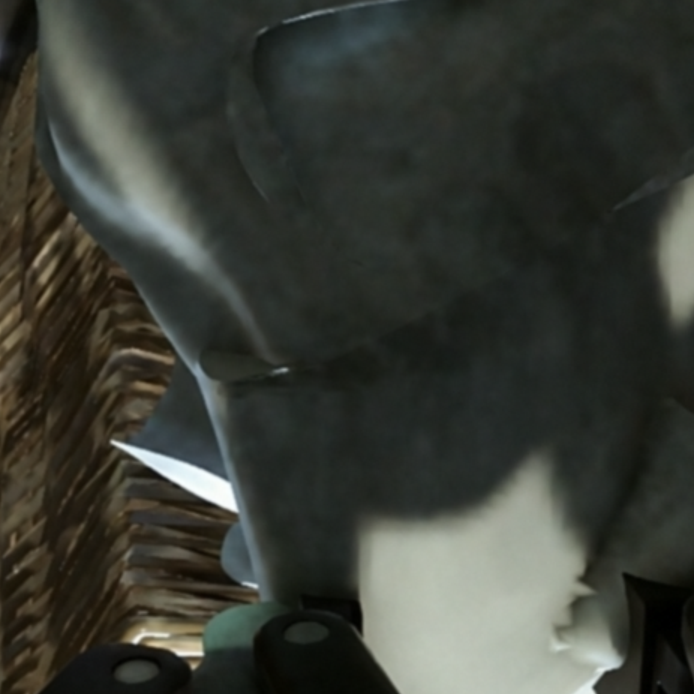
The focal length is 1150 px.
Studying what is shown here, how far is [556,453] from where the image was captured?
0.143 m

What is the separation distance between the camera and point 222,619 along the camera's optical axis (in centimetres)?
13.7

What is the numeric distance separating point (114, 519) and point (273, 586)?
25.9 cm

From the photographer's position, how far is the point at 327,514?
0.134 m

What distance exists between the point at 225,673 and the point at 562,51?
0.272 feet

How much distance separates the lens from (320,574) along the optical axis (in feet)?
0.446

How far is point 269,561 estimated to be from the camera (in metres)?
0.139

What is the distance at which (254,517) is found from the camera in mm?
139

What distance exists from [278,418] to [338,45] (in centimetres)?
5.0

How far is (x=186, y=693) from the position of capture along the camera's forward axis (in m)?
0.113

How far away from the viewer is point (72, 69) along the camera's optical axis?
0.157 metres

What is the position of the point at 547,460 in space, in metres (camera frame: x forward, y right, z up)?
(0.142, 0.024, -0.014)

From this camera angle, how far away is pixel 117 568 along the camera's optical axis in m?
0.374

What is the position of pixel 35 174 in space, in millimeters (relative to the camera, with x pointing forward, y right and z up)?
(590, -162, 89)

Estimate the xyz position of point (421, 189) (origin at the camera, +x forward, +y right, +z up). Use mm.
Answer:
(135, 8, 18)
